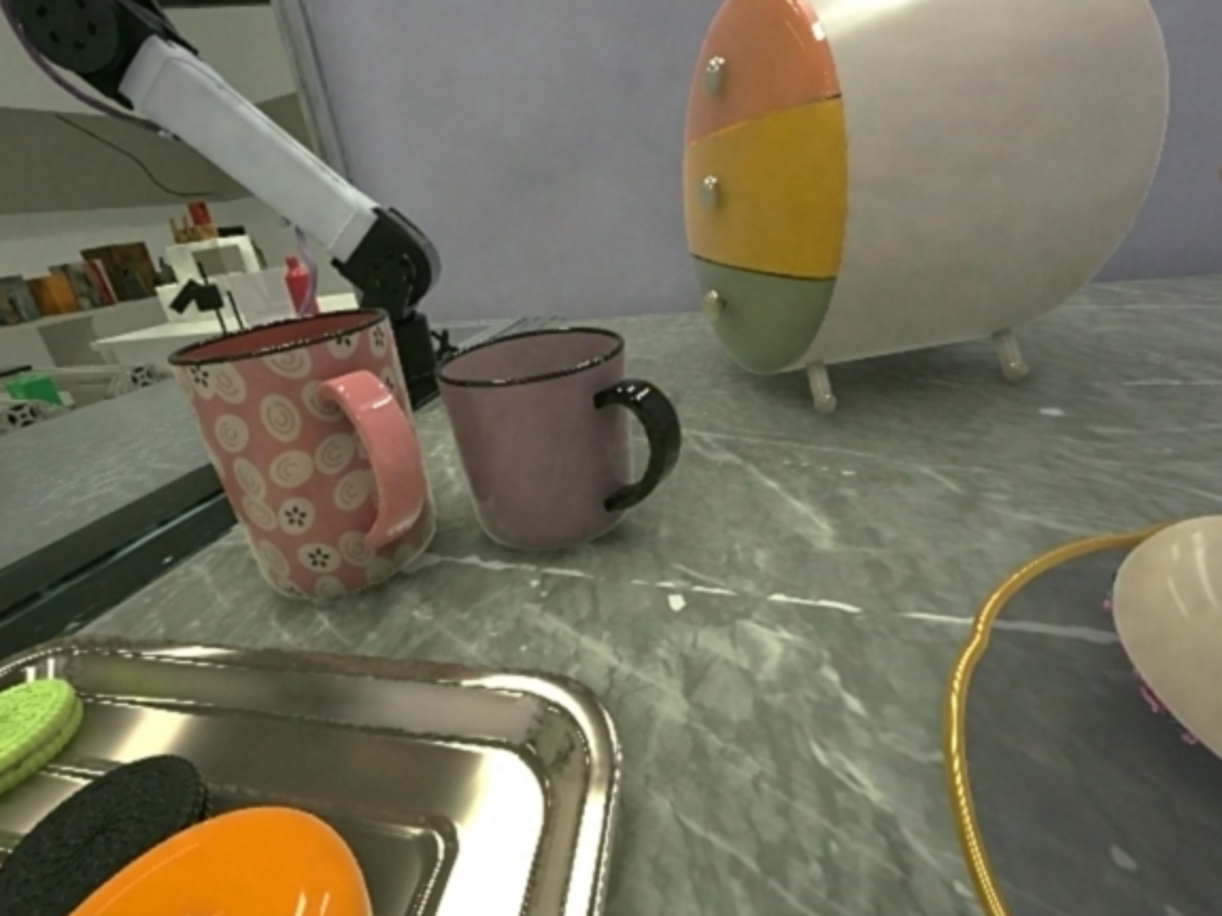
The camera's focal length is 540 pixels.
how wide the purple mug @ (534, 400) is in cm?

9.7

